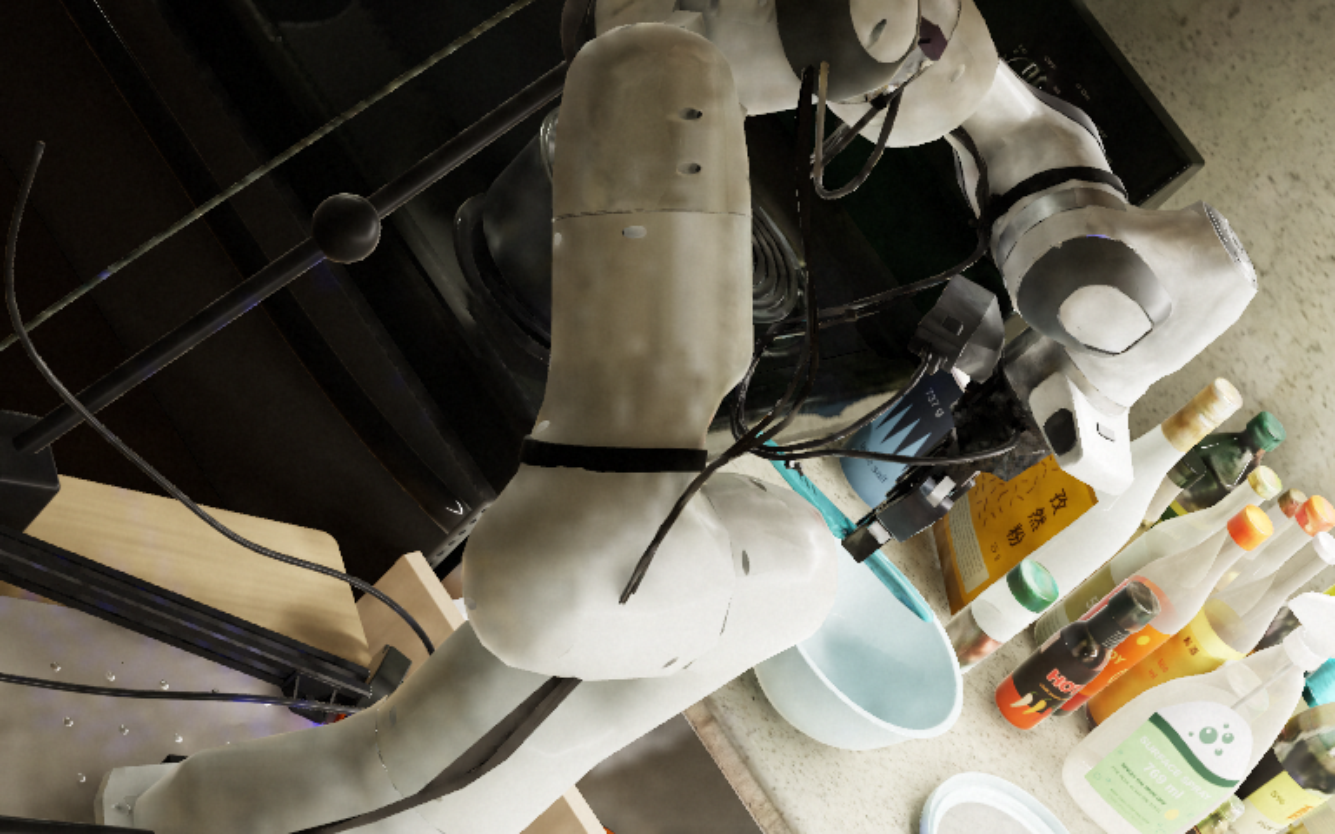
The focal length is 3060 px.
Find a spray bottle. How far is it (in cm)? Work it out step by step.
Pixel: (1177, 753)
Opposite edges: (1151, 688), (1234, 792)
Apparent size = sqrt((1234 - 1151)^2 + (792 - 688)^2) = 133 px
Real size ≈ 10.3 cm
Depth = focal length * real size / apparent size = 3060 * 10.3 / 133 = 237.0 cm
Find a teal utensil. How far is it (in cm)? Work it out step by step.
Pixel: (909, 598)
Opposite edges: (870, 556), (933, 619)
Apparent size = sqrt((933 - 870)^2 + (619 - 556)^2) = 89 px
Real size ≈ 6.6 cm
Depth = focal length * real size / apparent size = 3060 * 6.6 / 89 = 226.9 cm
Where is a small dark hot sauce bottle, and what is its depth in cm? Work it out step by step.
Pixel: (1075, 664)
Opposite edges: (1042, 644), (1079, 689)
Apparent size = sqrt((1079 - 1042)^2 + (689 - 644)^2) = 58 px
Real size ≈ 4.6 cm
Depth = focal length * real size / apparent size = 3060 * 4.6 / 58 = 242.7 cm
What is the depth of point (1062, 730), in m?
2.491
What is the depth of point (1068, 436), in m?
2.074
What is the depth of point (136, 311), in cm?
234.8
